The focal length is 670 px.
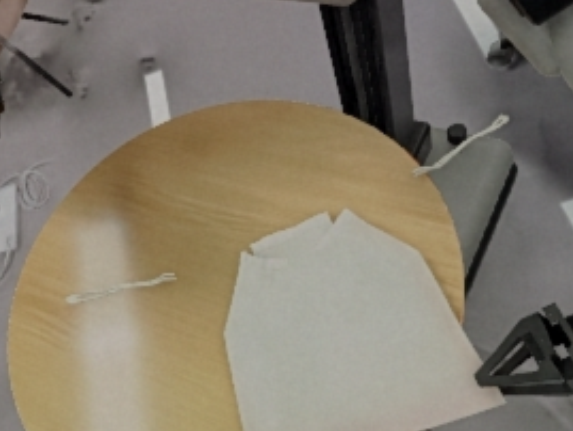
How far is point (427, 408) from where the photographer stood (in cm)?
71.0

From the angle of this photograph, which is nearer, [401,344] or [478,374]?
[478,374]

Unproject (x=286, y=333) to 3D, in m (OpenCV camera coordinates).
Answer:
(-0.002, 0.141, 0.788)

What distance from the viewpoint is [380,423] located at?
0.712 m

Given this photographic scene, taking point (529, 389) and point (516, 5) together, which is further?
point (529, 389)

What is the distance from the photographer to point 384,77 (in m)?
1.231

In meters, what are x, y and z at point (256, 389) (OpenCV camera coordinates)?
(-0.036, 0.202, 0.763)

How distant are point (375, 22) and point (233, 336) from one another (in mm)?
592

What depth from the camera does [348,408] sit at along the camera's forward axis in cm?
72.8

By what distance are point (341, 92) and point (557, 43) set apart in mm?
678

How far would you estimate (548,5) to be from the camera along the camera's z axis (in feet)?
1.977

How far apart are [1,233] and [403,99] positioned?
127.1 cm

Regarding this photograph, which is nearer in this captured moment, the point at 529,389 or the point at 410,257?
the point at 529,389

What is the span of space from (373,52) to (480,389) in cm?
64.2

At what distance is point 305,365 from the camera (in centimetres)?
76.3

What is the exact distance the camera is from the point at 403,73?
1.307m

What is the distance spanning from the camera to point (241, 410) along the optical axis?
29.75 inches
